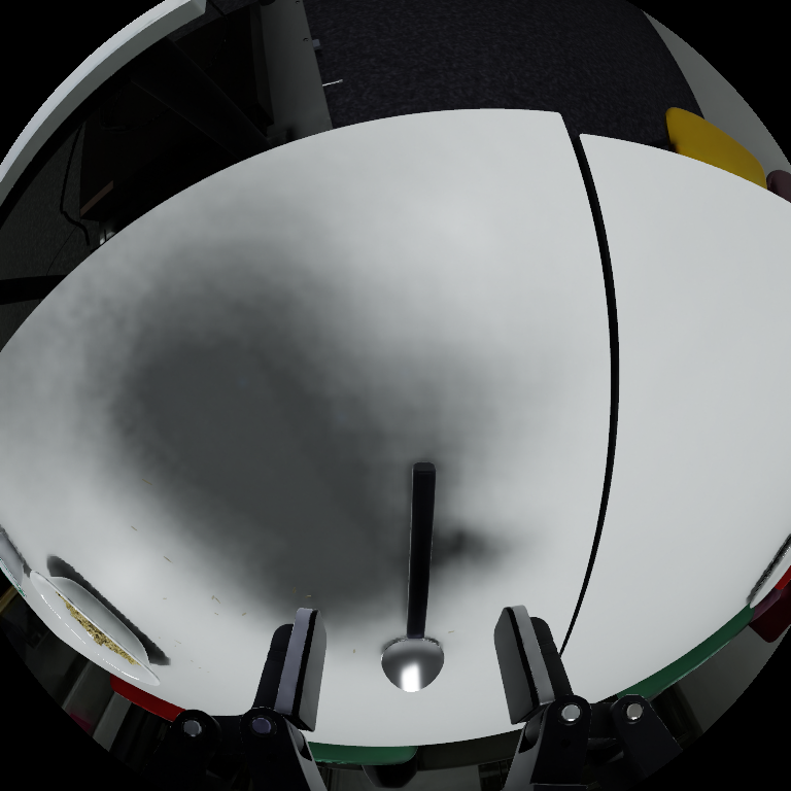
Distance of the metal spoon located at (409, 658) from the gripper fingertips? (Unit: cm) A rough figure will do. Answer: 14 cm
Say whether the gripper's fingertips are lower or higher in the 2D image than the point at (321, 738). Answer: higher
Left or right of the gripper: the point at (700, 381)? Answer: right
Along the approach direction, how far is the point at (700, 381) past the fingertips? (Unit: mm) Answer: 48 mm
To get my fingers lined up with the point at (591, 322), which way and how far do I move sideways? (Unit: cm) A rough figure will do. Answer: 7 cm right
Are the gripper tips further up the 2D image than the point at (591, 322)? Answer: no
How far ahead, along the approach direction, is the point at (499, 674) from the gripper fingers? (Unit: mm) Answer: 47 mm
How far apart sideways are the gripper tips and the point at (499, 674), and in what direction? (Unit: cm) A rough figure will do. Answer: 9 cm right
